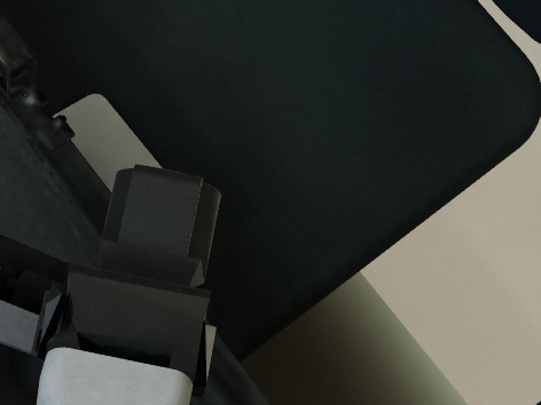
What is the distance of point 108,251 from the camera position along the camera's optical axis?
0.694 meters

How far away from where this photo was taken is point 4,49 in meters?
0.955

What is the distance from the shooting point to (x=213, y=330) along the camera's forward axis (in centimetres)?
68.1

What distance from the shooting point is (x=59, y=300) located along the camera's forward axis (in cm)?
64.0

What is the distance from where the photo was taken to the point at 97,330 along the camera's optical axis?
0.622 meters

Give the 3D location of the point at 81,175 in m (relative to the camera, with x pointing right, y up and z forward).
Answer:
(-0.134, 0.019, 0.992)

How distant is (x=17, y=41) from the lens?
0.959 meters

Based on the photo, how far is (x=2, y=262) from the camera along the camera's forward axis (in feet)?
2.620

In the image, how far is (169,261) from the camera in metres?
0.695

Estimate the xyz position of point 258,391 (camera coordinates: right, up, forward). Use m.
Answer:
(-0.008, -0.129, 0.964)

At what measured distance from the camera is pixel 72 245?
978 millimetres
